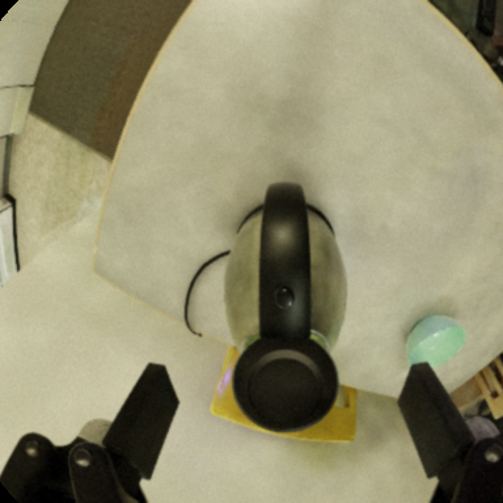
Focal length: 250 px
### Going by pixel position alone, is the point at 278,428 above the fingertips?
No

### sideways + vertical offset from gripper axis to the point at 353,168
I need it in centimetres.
Right 9.6 centimeters, up 8.0 centimeters

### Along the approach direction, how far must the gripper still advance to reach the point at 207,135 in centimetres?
About 28.4 centimeters

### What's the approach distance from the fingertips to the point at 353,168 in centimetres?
About 29.5 centimeters

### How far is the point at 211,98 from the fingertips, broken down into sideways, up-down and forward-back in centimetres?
Left 10.5 centimeters, up 18.1 centimeters, forward 27.4 centimeters

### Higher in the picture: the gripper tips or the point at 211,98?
The point at 211,98

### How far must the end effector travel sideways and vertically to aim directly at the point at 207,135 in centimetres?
Left 11.4 centimeters, up 12.9 centimeters

